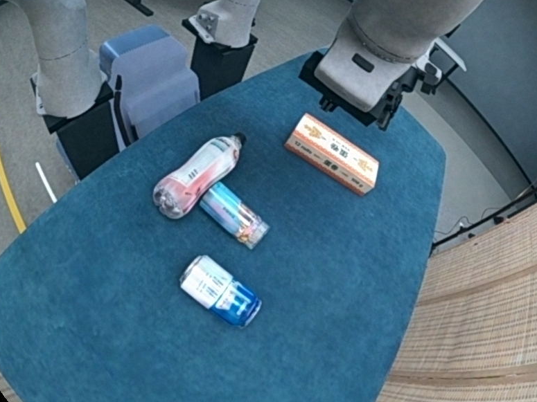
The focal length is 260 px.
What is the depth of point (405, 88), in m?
0.55
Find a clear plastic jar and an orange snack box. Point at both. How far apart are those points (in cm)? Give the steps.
Clear plastic jar: pixel (225, 203), depth ≈ 39.5 cm
Orange snack box: pixel (334, 147), depth ≈ 58.1 cm
Offset in the image plane ≈ 22.6 cm
Depth offset = 58.1 - 39.5 = 18.6 cm
Distance = √(offset in the image plane² + depth offset²) = √(22.6² + 18.6²) = 29.3 cm
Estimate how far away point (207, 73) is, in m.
0.75
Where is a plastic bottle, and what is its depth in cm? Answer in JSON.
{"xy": [208, 158], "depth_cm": 40.9}
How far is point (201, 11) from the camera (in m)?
0.64
